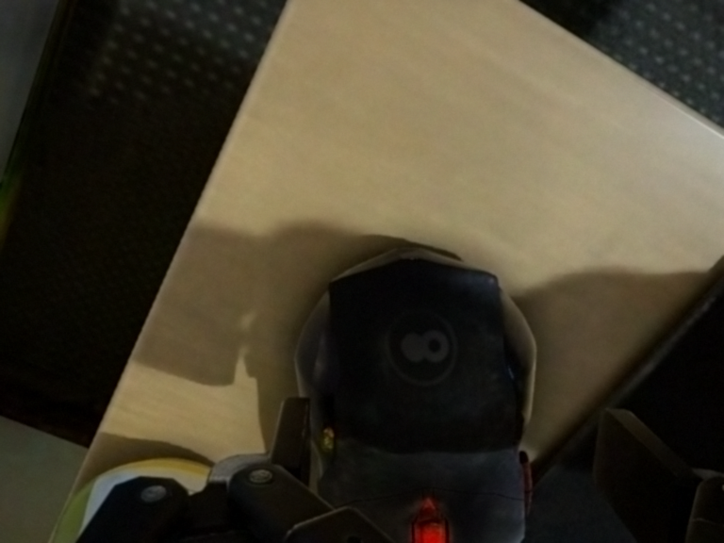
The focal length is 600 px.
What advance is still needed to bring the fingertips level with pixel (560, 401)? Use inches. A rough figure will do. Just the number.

1

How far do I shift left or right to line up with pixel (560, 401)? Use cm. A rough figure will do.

4 right

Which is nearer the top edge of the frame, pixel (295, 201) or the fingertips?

Pixel (295, 201)

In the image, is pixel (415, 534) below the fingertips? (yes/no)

Yes

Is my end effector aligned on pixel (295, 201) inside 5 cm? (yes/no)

No

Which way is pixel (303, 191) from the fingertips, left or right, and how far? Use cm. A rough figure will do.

4 left

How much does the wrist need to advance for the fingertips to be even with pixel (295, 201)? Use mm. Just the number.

8

